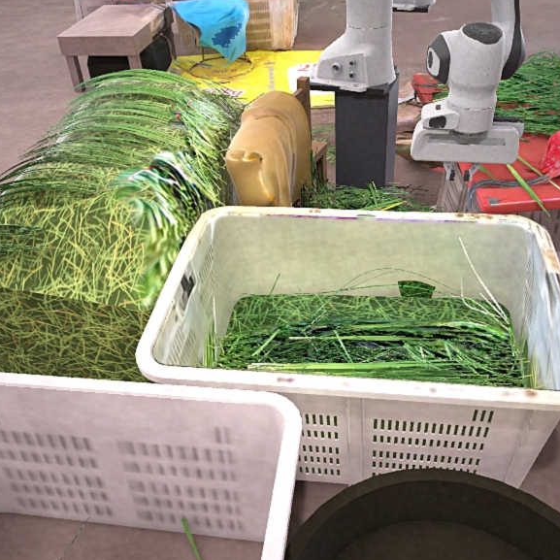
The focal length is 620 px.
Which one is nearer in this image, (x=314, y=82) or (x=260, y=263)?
(x=260, y=263)

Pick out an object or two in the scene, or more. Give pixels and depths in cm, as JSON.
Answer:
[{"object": "blue plastic bag", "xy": [210, 17], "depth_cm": 267.8}, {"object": "crate", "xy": [141, 453], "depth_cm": 99.5}]

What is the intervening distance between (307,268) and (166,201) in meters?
0.336

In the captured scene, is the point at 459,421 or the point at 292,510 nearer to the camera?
the point at 459,421

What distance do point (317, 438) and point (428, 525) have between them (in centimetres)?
22.2

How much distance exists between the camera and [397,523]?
0.932 meters

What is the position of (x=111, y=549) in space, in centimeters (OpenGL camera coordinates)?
(-29.4, -46.9, -108.3)

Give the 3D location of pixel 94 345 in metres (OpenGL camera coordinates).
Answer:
(-0.360, -0.128, -1.203)

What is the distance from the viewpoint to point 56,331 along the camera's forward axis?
3.972ft

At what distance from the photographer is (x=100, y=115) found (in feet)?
4.770

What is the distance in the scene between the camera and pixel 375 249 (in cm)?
128.6

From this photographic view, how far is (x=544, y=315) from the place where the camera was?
1080 millimetres

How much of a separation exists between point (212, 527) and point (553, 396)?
602 mm

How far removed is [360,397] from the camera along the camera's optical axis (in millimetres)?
903

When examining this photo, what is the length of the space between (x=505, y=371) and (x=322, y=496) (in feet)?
1.338

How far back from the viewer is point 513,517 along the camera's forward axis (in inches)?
34.49

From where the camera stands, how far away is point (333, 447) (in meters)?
1.068
